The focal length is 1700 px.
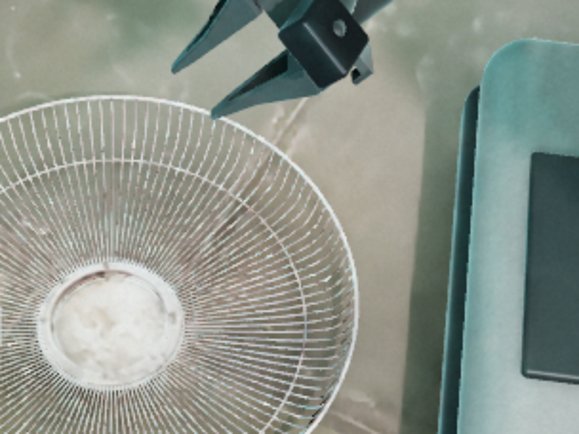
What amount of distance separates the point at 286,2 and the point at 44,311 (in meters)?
0.561

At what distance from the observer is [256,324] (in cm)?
147.0

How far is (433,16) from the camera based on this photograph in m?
1.674

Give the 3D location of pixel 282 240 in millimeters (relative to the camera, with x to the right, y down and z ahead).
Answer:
(-6, 21, 1528)

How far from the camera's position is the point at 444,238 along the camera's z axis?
1.538 metres

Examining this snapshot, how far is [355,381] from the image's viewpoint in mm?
1457

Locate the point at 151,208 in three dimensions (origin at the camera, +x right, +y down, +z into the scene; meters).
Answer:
(-0.125, -0.008, 1.539)

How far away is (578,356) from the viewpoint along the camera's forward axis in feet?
4.105

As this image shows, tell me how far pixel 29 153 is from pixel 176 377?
25.5 centimetres

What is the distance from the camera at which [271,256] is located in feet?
4.939

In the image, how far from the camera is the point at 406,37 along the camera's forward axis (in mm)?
1658

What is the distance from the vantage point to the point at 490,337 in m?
1.274

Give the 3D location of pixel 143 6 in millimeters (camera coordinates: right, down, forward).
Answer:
(-143, -207, 1662)

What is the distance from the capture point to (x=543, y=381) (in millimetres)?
1247
